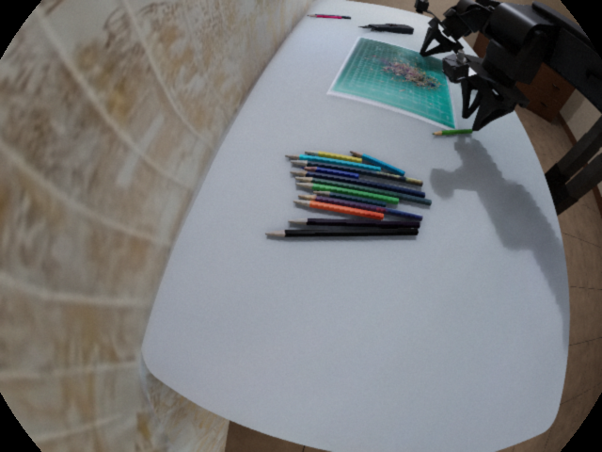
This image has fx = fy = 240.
**The spot at 323,39 and the spot at 350,3: which one is nearer to the camera?**
the spot at 323,39

**The green cutting mat near 369,88 and the orange pencil near 339,207: which one is nearer to the camera?**
the orange pencil

**The spot at 463,203 and the spot at 329,118: which one is nearer to the camera?**
the spot at 463,203

**How far is the dark green pencil near 339,185 from me, looking through this camera, in centimetres?**
approximately 26.3 cm

**What's the distance from my viewpoint to the black pencil near 331,233, in centimetres?**
approximately 23.9 cm

